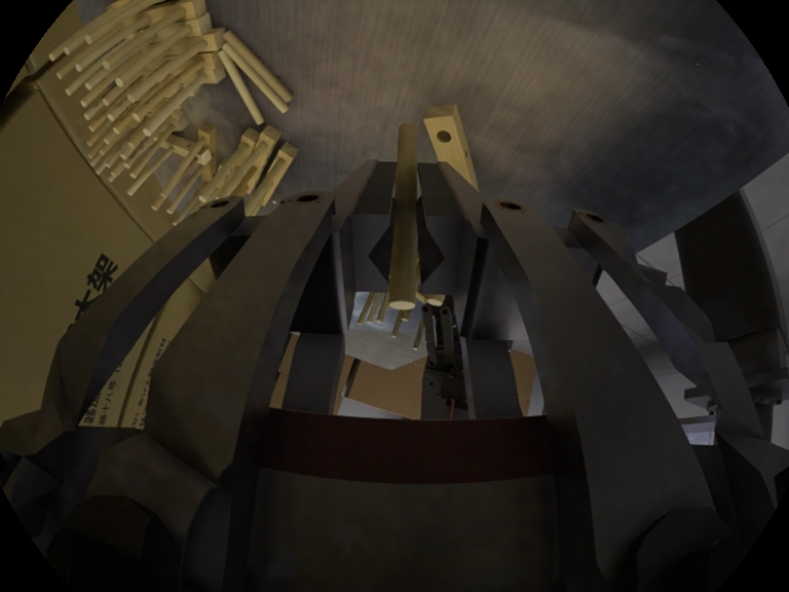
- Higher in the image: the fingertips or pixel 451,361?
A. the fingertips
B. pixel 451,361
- A
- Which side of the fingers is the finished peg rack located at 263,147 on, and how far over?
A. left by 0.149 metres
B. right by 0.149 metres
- A
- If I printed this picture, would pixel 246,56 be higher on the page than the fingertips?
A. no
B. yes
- B
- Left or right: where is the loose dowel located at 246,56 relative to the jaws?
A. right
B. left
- B
